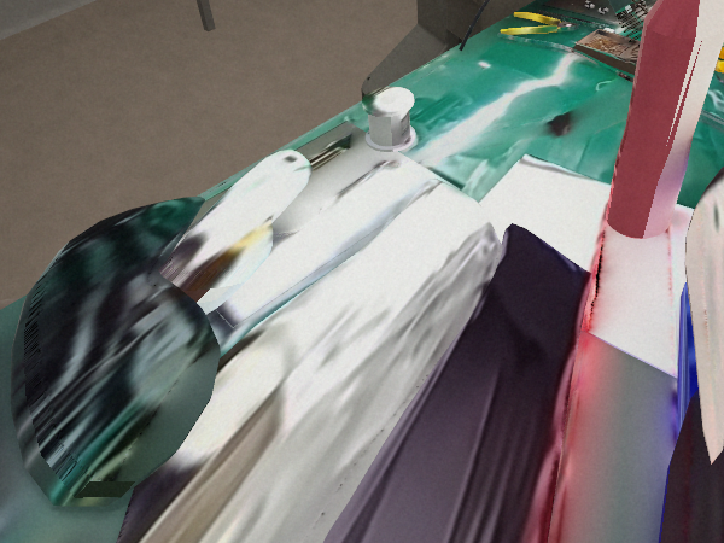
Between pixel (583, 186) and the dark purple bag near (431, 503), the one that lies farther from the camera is pixel (583, 186).
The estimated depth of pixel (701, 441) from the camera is 55.5 cm.
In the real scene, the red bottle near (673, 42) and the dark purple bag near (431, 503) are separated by 46.8 cm, point to point.
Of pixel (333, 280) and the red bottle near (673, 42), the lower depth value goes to the red bottle near (673, 42).
